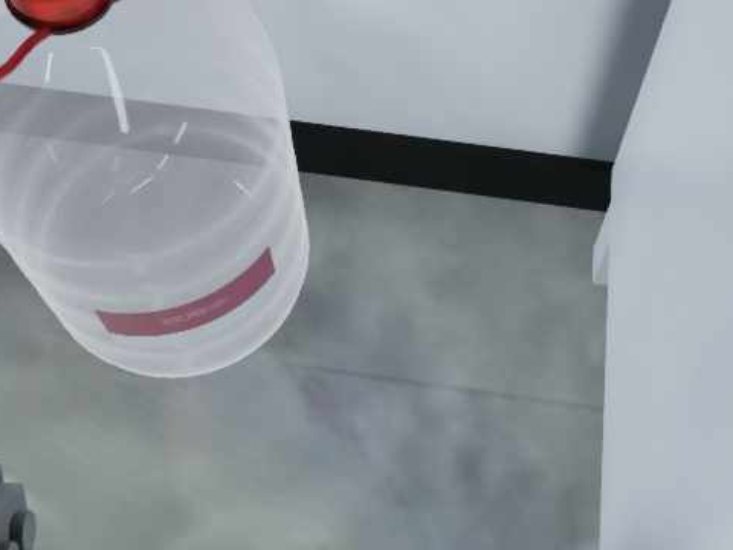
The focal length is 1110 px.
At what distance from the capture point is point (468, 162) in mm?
1164

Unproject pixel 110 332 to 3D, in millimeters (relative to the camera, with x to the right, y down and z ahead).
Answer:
(-228, 51, 996)

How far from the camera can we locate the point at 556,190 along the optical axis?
1185mm

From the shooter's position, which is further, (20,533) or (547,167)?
(547,167)

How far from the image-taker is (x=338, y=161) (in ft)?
3.960

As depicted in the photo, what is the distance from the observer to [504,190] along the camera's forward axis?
1.204m

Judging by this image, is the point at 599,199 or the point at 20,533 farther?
the point at 599,199

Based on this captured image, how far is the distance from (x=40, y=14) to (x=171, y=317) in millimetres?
306

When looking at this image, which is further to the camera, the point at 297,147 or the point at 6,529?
the point at 297,147

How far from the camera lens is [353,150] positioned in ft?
3.872

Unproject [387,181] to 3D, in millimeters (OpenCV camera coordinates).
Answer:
(23, -104, 1229)

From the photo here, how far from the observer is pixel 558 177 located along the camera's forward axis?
45.73 inches

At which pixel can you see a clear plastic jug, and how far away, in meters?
[109, 190], 0.800 meters

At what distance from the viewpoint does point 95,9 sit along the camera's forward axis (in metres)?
0.761

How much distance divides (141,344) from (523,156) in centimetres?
43.2

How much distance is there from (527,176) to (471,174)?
61 millimetres

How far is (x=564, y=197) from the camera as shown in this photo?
119.8cm

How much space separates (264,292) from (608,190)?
39.2 cm
